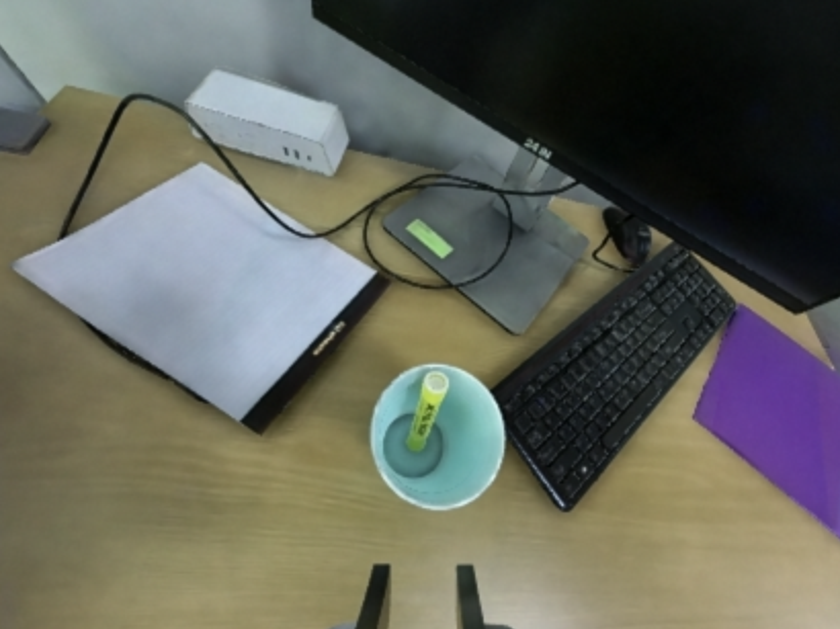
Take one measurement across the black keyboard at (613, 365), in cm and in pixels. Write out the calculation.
Physical size ≈ 14.1 cm
Edge pixels: (573, 319), (652, 411)
Apparent size = √((652 - 573)² + (411 - 319)²) = 121 px
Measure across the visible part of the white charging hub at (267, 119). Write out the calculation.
Physical size ≈ 9.8 cm
Edge pixels: (255, 155), (279, 84)
Apparent size = √((279 - 255)² + (155 - 84)²) = 75 px
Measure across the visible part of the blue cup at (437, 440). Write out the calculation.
Physical size ≈ 9.6 cm
Edge pixels: (437, 365), (437, 509)
Apparent size = 509 - 365 = 144 px
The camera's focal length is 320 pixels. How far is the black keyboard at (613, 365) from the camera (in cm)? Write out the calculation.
Depth = focal length · physical size / apparent size = 320 · 14.1 / 121 = 37.3 cm
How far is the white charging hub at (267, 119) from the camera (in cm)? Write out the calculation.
Depth = focal length · physical size / apparent size = 320 · 9.8 / 75 = 41.8 cm
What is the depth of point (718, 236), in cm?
26.8
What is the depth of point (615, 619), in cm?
30.0
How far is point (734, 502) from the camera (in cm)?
37.4
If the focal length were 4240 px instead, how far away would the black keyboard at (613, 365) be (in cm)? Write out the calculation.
Depth = focal length · physical size / apparent size = 4240 · 14.1 / 121 = 494.1 cm
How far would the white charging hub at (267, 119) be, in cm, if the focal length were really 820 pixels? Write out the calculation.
Depth = focal length · physical size / apparent size = 820 · 9.8 / 75 = 107.1 cm
